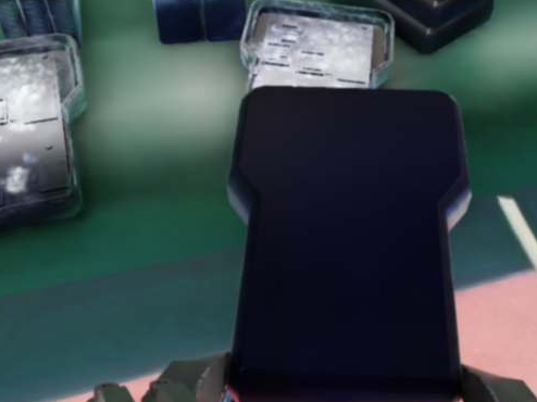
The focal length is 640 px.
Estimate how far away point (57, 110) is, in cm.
39.5
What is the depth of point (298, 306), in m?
0.223
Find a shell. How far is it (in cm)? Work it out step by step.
Pixel: (314, 331)
Edge pixels: (243, 247), (451, 254)
Apparent size = √((451 − 243)² + (254 − 247)²) = 208 px
Real size ≈ 7.7 cm
Depth = focal length × real size / apparent size = 640 × 7.7 / 208 = 23.7 cm
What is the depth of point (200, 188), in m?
0.392
